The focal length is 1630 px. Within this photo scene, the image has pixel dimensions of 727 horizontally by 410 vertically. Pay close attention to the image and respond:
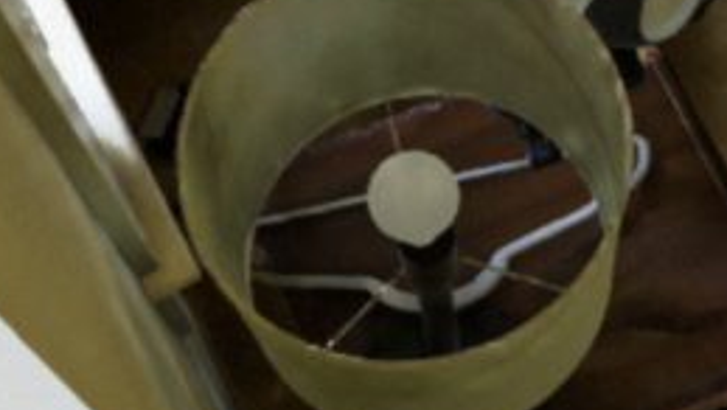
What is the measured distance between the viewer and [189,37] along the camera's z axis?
2.18 metres

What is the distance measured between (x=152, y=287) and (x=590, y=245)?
40.2 centimetres

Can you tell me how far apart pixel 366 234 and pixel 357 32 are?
39.3cm

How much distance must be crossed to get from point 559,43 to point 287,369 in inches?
10.86

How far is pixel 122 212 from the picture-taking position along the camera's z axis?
120.1 centimetres

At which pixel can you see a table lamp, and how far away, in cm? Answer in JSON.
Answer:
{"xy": [405, 29], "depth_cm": 113.3}

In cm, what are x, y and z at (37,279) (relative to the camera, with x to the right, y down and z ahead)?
(-12.9, 2.9, 66.0)

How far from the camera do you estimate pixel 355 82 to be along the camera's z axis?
1.19 m

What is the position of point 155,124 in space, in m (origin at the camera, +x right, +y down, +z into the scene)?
(-0.265, -0.102, 2.101)

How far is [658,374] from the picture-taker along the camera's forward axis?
4.628 ft

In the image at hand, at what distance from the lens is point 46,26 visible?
1411 millimetres

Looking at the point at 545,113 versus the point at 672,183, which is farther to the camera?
the point at 672,183

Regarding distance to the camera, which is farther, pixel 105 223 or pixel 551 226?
pixel 551 226

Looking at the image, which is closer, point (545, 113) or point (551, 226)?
point (545, 113)

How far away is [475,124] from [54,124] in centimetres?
55.4

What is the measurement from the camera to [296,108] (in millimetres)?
1172

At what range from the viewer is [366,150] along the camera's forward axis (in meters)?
1.52

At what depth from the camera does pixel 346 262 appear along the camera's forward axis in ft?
4.86
